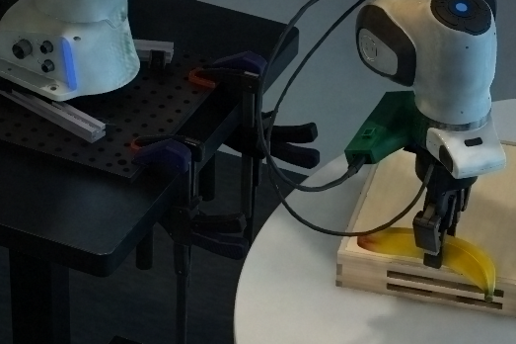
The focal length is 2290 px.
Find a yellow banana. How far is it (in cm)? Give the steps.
Position in the image: (480, 264)
Endpoints: (463, 274), (482, 252)
Apparent span = √((482 − 463)² + (274 − 252)²) = 29 px
Actual span ≈ 3.6 cm
Depth = focal length × actual span / apparent span = 2290 × 3.6 / 29 = 284.3 cm
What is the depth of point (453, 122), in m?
2.597
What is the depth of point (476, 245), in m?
2.879
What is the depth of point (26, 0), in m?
3.115
